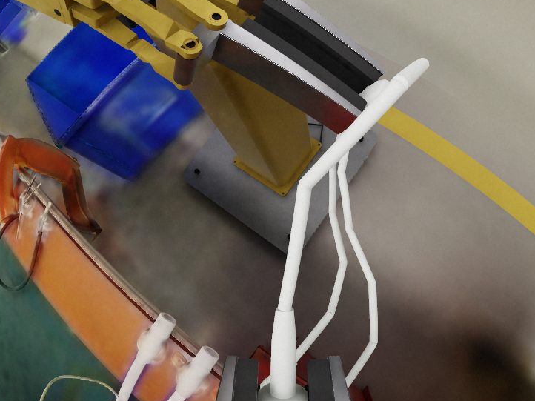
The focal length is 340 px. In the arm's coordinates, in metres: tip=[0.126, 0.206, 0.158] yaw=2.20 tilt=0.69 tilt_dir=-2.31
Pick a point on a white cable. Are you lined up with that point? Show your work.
White cable: pixel (366, 117)
Spot straight below the gripper: (300, 348)
Offset right in the picture: about 0.028 m
Offset up in the picture: about 0.076 m
Picture right, in the arm's axes = (cos(yaw), sin(yaw)) = (cos(2.20), sin(2.20)) = (-0.589, 0.808)
Picture up, in the arm's axes = (-sin(yaw), cos(yaw)) = (-0.808, -0.589)
Move = offset right * picture right + offset up * picture up = 0.028 * (-0.589, 0.808) + 0.076 * (-0.808, -0.589) = (-0.078, -0.022) m
Goal = tip + move = (0.126, 0.206) + (-0.078, -0.022) = (0.048, 0.184) m
Length of the move = sqrt((-0.078)^2 + (-0.022)^2) = 0.081 m
Lined up (within 0.02 m)? 0.081 >= 0.02, so no
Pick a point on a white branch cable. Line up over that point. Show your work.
White branch cable: pixel (344, 262)
Spot straight below the gripper: (300, 348)
Offset right in the picture: about 0.026 m
Offset up in the picture: about 0.051 m
Picture right, in the arm's axes = (cos(yaw), sin(yaw)) = (cos(2.20), sin(2.20)) = (-0.589, 0.808)
Picture up, in the arm's axes = (-sin(yaw), cos(yaw)) = (-0.808, -0.589)
Move = offset right * picture right + offset up * picture up = 0.026 * (-0.589, 0.808) + 0.051 * (-0.808, -0.589) = (-0.057, -0.009) m
Goal = tip + move = (0.126, 0.206) + (-0.057, -0.009) = (0.069, 0.197) m
Length of the move = sqrt((-0.057)^2 + (-0.009)^2) = 0.058 m
Lined up before moving (within 0.02 m)? 0.058 >= 0.02, so no
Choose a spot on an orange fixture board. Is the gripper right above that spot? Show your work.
Orange fixture board: pixel (50, 256)
Spot straight below the gripper: (300, 348)
Offset right in the picture: about -0.202 m
Offset up in the picture: about 0.053 m
Picture right, in the arm's axes = (cos(yaw), sin(yaw)) = (cos(2.20), sin(2.20)) = (-0.589, 0.808)
Picture up, in the arm's axes = (-sin(yaw), cos(yaw)) = (-0.808, -0.589)
Move = offset right * picture right + offset up * picture up = -0.202 * (-0.589, 0.808) + 0.053 * (-0.808, -0.589) = (0.076, -0.194) m
Goal = tip + move = (0.126, 0.206) + (0.076, -0.194) = (0.202, 0.012) m
Length of the move = sqrt(0.076^2 + (-0.194)^2) = 0.208 m
Lined up (within 0.02 m)? 0.208 >= 0.02, so no
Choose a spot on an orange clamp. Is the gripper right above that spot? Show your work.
Orange clamp: pixel (49, 163)
Spot straight below the gripper: (300, 348)
Offset right in the picture: about -0.262 m
Offset up in the picture: about 0.155 m
Picture right, in the arm's axes = (cos(yaw), sin(yaw)) = (cos(2.20), sin(2.20)) = (-0.589, 0.808)
Picture up, in the arm's axes = (-sin(yaw), cos(yaw)) = (-0.808, -0.589)
Move = offset right * picture right + offset up * picture up = -0.262 * (-0.589, 0.808) + 0.155 * (-0.808, -0.589) = (0.029, -0.303) m
Goal = tip + move = (0.126, 0.206) + (0.029, -0.303) = (0.155, -0.097) m
Length of the move = sqrt(0.029^2 + (-0.303)^2) = 0.304 m
Lined up (within 0.02 m)? 0.304 >= 0.02, so no
